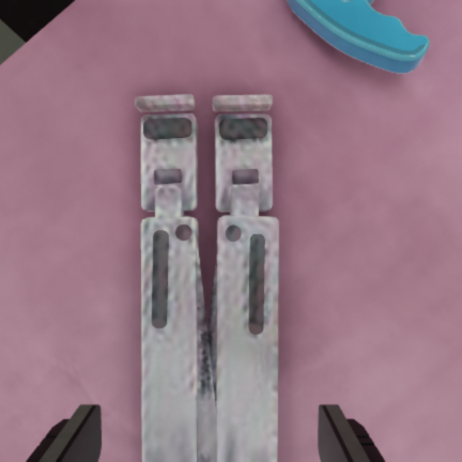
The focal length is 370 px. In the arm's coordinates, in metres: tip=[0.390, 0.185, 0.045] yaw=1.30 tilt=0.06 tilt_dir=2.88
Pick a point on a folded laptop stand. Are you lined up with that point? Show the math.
Folded laptop stand: pixel (187, 394)
Spot straight below the gripper: (212, 389)
Gap right in the image ≈ -0.011 m
Gap up in the image ≈ -0.001 m
Image right, in the arm's axes = (cos(yaw), sin(yaw)) = (cos(1.30), sin(1.30)) = (0.267, 0.964)
Image up, in the arm's axes = (-sin(yaw), cos(yaw)) = (-0.964, 0.267)
Move = gap right * image right + gap up * image up = -0.011 * (0.267, 0.964) + (-0.001) * (-0.964, 0.267) = (-0.002, -0.011) m
Goal = tip + move = (0.390, 0.185) + (-0.002, -0.011) = (0.388, 0.174) m
Length of the move = sqrt((-0.002)^2 + (-0.011)^2) = 0.011 m
Lined up (within 0.02 m)? 0.011 < 0.02, so yes
